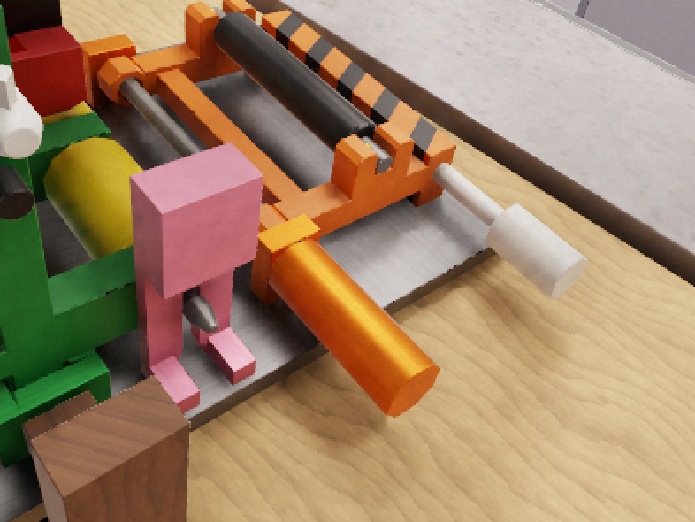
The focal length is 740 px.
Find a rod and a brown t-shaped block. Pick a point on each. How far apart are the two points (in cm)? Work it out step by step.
Rod: pixel (343, 301), depth ≈ 17.8 cm
Brown t-shaped block: pixel (76, 457), depth ≈ 11.7 cm
Difference across the image ≈ 4.1 cm
Depth difference = 17.8 - 11.7 = 6.1 cm
Total distance = sqrt(difference across the image^2 + depth difference^2) = sqrt(4.1^2 + 6.1^2) = 7.3 cm
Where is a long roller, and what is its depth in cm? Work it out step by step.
Location: (305, 91)
Edge pixels: (284, 107), (314, 72)
Size in the image = sqrt((314 - 284)^2 + (107 - 72)^2) = 46 px
True size ≈ 1.4 cm
Depth = focal length * true size / size in the image = 740 * 1.4 / 46 = 22.5 cm
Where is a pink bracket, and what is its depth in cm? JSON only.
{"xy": [184, 202], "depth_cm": 13.4}
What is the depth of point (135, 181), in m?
0.136
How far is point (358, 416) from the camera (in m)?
0.189
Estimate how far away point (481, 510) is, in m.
0.176
